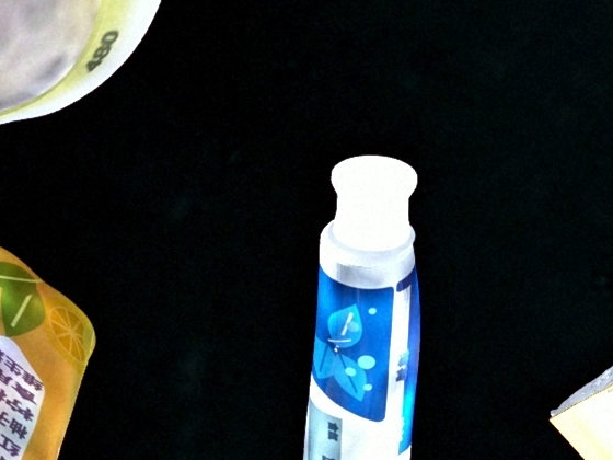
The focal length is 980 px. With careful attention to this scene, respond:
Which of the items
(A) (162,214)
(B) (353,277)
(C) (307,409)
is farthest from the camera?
(C) (307,409)

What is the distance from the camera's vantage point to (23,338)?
0.305 metres

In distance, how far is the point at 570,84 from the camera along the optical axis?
12.52 inches

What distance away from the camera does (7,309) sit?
30.8cm

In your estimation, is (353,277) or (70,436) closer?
(353,277)

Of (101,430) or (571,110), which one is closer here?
(571,110)

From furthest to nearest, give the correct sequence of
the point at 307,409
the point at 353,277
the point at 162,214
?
the point at 307,409 → the point at 162,214 → the point at 353,277

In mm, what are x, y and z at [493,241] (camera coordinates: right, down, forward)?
(65, 4, 342)

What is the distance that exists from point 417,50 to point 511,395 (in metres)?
0.139

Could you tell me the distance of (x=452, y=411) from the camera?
0.372m

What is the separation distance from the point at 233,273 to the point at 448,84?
9.8 centimetres

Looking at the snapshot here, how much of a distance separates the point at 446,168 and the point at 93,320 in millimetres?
135

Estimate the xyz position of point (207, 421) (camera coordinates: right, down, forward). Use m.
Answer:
(-0.037, 0.072, 0.371)

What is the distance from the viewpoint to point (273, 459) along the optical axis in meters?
0.380

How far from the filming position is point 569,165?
330 mm

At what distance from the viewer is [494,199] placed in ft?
1.099

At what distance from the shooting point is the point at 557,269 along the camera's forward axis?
0.347m

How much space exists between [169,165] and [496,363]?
0.141 metres

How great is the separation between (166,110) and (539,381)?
17.1 cm

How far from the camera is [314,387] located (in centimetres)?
34.2

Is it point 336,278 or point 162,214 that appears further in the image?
point 162,214

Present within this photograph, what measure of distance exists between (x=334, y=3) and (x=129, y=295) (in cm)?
12.4

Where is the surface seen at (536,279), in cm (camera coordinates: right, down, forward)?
(8.2, 1.8, 34.9)
